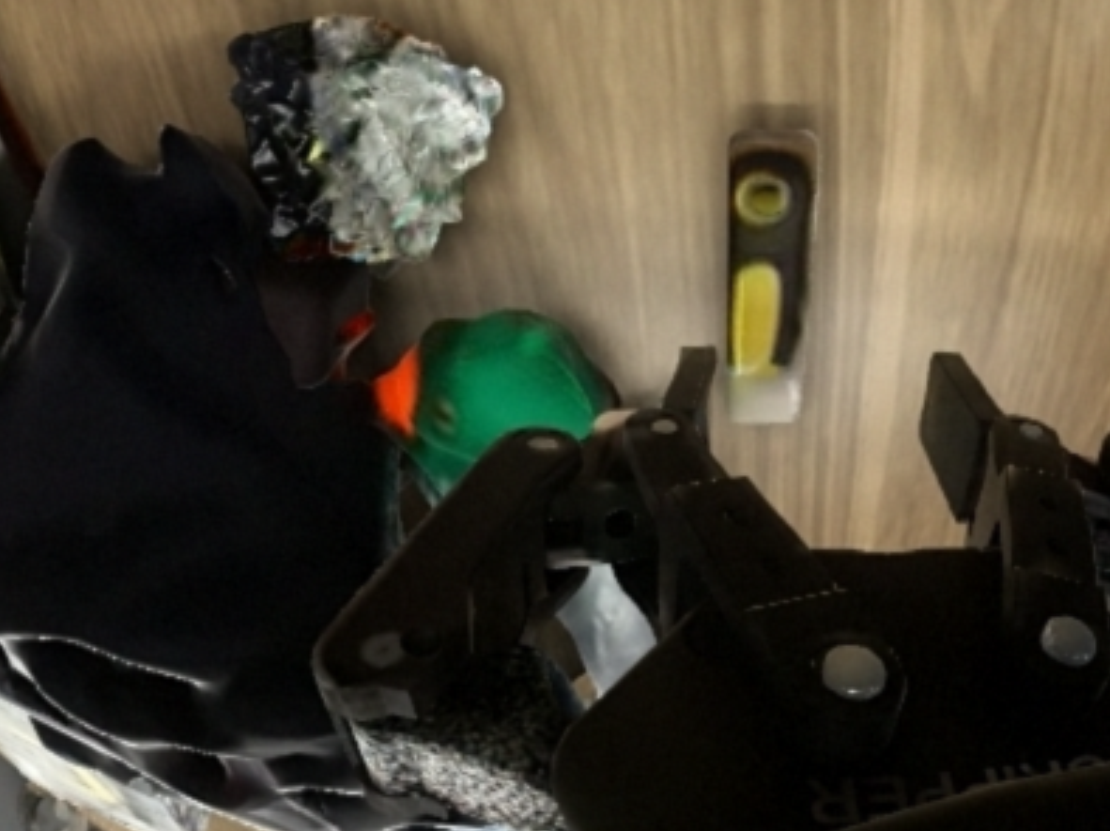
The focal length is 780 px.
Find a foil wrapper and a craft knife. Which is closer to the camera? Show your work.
Foil wrapper: at (325, 102), depth: about 18.7 cm
Craft knife: at (790, 176), depth: about 21.3 cm
Comparison: 18.7 < 21.3
Closer: foil wrapper
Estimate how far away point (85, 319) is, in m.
0.188
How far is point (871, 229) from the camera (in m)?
0.236
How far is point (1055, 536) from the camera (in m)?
0.087
